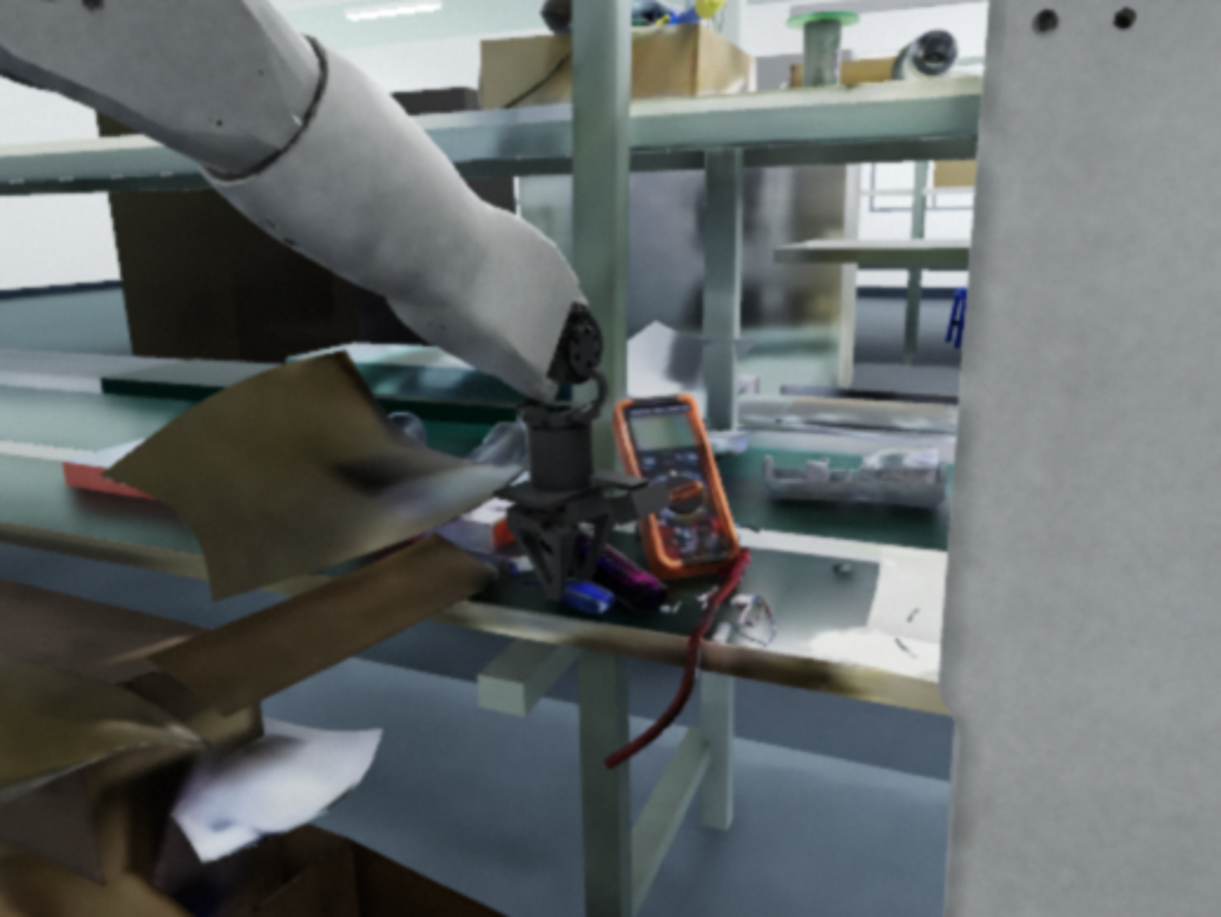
Prompt: What's the 3D distance the crumpled white sheet @ (239, 814) to the orange multimeter @ (651, 434)? A rough figure will do. Write numbers in words.
Response: Fifty-six centimetres.

Prompt: How long is it, the crumpled white sheet @ (239, 814)? A rough figure will do. Write numbers in words.
Response: Eighteen centimetres.

